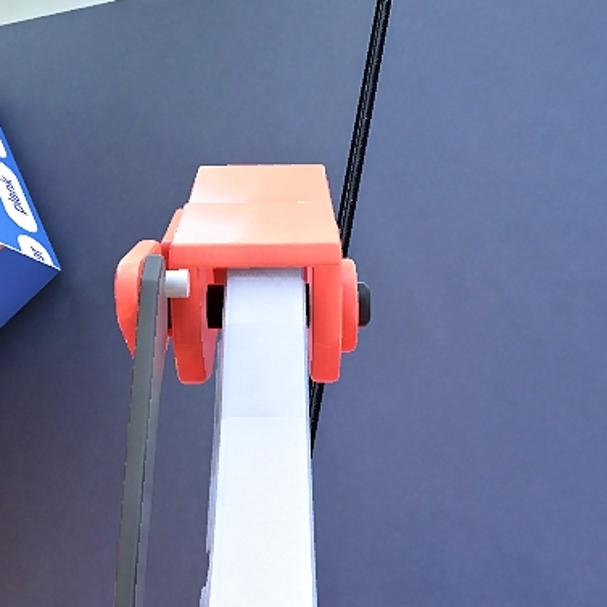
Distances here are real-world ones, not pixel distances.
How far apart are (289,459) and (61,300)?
23.5 centimetres

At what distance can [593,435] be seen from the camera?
0.724 ft

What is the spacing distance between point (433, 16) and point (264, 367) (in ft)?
0.64

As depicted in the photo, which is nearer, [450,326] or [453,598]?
[453,598]

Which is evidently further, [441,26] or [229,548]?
[441,26]

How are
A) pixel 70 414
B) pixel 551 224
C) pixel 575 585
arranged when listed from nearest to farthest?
pixel 575 585 → pixel 551 224 → pixel 70 414

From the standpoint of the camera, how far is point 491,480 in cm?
23.0

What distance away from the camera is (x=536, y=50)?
0.859ft

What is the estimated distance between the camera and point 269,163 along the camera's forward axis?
302mm

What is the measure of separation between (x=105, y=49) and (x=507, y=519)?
0.27m

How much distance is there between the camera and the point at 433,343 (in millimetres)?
250

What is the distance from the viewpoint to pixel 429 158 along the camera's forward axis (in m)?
0.27

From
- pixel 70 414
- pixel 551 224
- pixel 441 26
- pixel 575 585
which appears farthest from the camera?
pixel 70 414

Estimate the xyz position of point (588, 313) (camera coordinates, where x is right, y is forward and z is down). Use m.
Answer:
(0.080, 0.230, 0.003)

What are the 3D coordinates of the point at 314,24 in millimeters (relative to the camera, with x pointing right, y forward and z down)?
(4, 312, -108)

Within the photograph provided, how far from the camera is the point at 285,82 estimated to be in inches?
12.21

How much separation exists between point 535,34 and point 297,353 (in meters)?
0.18

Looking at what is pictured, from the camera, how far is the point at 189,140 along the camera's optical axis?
32.7 centimetres

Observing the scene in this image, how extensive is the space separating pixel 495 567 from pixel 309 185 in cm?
11.6

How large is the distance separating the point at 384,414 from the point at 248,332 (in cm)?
12.1

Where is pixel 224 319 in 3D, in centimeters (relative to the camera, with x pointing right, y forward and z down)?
(-1.4, 14.1, 0.3)

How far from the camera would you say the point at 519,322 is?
239 millimetres

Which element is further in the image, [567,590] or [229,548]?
[567,590]
